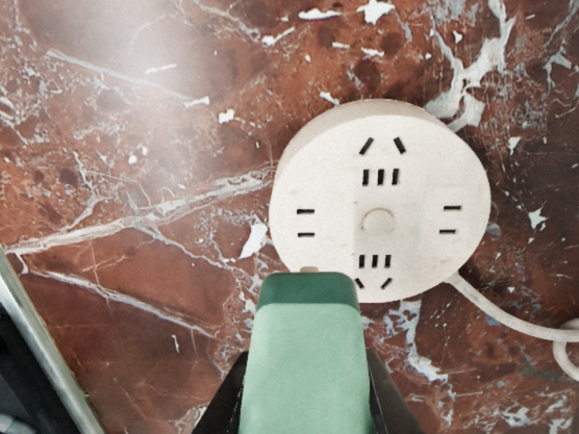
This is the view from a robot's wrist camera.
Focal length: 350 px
Operator: How far ahead along the tool axis is the beige round power strip cord from the TCP? Tell me briefly.
Robot: 3.4 inches forward.
Operator: How deep is the beige round power strip at pixel x=420, y=227 relative to the fingertips, in the gripper's pointing direction? Tell me briefly.
Robot: Approx. 2.9 inches.
Operator: In which lateral direction, left or right, does the beige round power strip at pixel x=420, y=227 sit relative to the gripper? Tell me briefly.
Robot: Confirmed: right.
Operator: Side offset from my fingertips to the beige round power strip cord? Tell me briefly.
Robot: 3.8 inches right or so.
